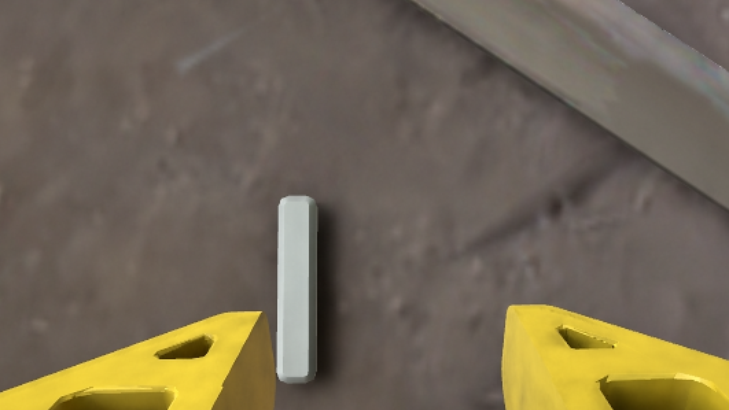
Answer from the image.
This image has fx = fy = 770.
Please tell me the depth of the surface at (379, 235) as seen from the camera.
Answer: The surface at (379, 235) has a depth from the camera of 15.1 cm.
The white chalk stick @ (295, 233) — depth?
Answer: The z-distance from the camera to the white chalk stick @ (295, 233) is 14.6 cm.
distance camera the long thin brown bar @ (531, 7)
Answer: Looking through the camera, the long thin brown bar @ (531, 7) is about 15.3 cm away.
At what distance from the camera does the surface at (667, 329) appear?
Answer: The surface at (667, 329) has a depth from the camera of 14.8 cm.
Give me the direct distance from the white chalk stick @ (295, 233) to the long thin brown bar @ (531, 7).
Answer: The real-world distance between the white chalk stick @ (295, 233) and the long thin brown bar @ (531, 7) is approximately 6.5 cm.
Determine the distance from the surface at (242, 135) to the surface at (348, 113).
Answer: Measured point to point, the surface at (242, 135) and the surface at (348, 113) are 2.1 cm apart.
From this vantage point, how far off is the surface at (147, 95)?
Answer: The depth at the surface at (147, 95) is 15.6 cm.
